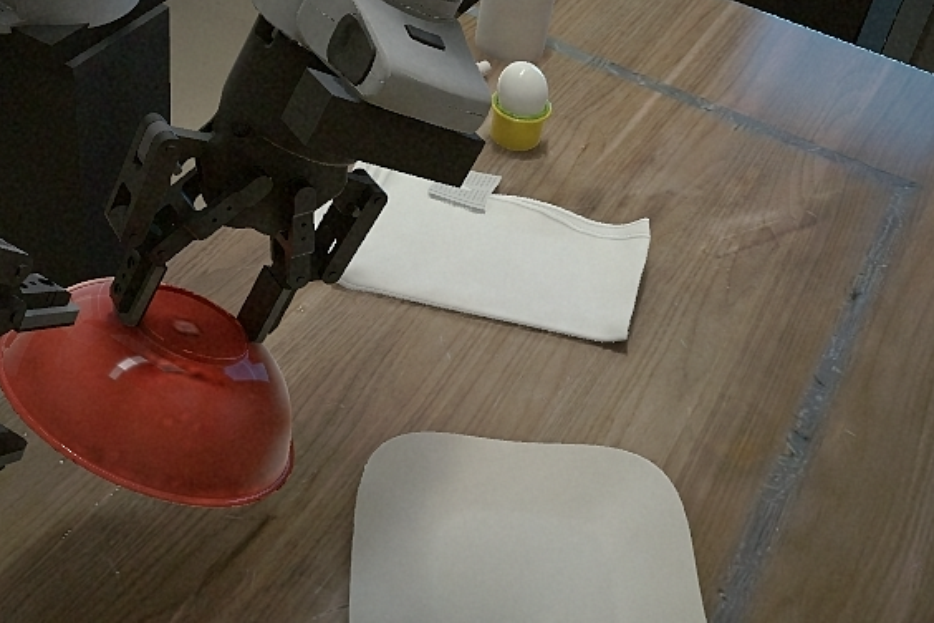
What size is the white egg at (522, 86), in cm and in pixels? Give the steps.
Real size ≈ 4.6 cm
Endpoints: (522, 61), (522, 115)
Apparent size = 115 − 61 = 54 px
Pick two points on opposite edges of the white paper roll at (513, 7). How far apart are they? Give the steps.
Real size ≈ 6.9 cm
Endpoints: (481, 1), (551, 15)
Apparent size = √((551 − 481)² + (15 − 1)²) = 71 px
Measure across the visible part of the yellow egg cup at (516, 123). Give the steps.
Real size ≈ 4.6 cm
Endpoints: (491, 117), (542, 130)
Apparent size = √((542 − 491)² + (130 − 117)²) = 53 px
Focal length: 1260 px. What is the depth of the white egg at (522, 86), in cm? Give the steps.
Depth = focal length × real size ÷ apparent size = 1260 × 4.6 ÷ 54 = 107.3 cm
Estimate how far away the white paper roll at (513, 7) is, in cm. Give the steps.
Depth = focal length × real size ÷ apparent size = 1260 × 6.9 ÷ 71 = 122.5 cm
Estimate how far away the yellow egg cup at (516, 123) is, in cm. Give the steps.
Depth = focal length × real size ÷ apparent size = 1260 × 4.6 ÷ 53 = 109.4 cm
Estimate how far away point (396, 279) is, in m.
0.96
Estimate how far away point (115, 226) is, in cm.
59.2
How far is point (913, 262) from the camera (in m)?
1.06
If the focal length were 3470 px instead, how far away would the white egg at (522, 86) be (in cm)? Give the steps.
Depth = focal length × real size ÷ apparent size = 3470 × 4.6 ÷ 54 = 295.6 cm
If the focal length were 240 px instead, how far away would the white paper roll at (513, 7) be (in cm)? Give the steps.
Depth = focal length × real size ÷ apparent size = 240 × 6.9 ÷ 71 = 23.3 cm
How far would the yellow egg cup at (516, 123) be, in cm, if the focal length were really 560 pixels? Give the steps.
Depth = focal length × real size ÷ apparent size = 560 × 4.6 ÷ 53 = 48.6 cm
